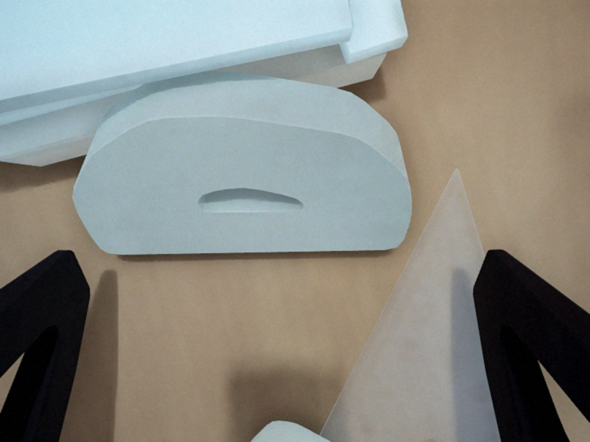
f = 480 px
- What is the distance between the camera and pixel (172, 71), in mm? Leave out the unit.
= 86
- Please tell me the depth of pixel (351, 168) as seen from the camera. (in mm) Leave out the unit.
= 95
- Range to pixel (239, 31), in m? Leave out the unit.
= 0.083
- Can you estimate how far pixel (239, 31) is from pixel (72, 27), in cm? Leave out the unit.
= 2.9
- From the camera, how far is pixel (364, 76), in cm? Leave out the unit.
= 11.8
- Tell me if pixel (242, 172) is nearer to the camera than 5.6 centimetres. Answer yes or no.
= No
